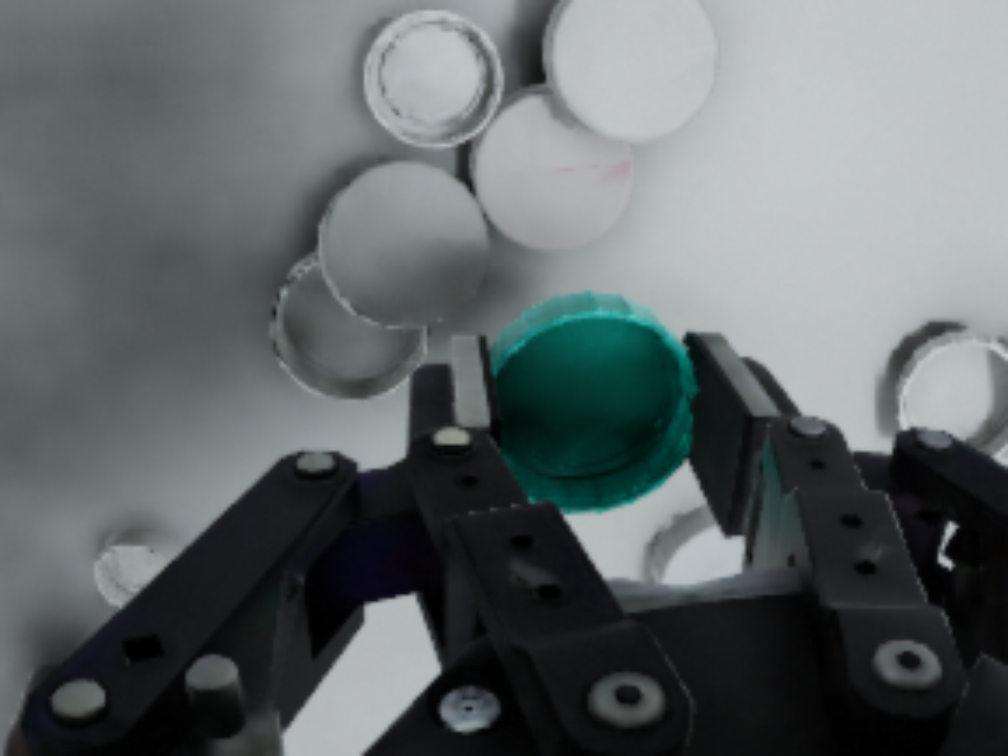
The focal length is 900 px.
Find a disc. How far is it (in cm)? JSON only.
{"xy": [418, 260], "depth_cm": 20.9}
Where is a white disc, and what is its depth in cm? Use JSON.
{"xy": [656, 82], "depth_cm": 19.1}
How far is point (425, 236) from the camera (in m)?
0.21
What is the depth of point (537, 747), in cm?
7.0
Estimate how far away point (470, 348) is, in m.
0.15
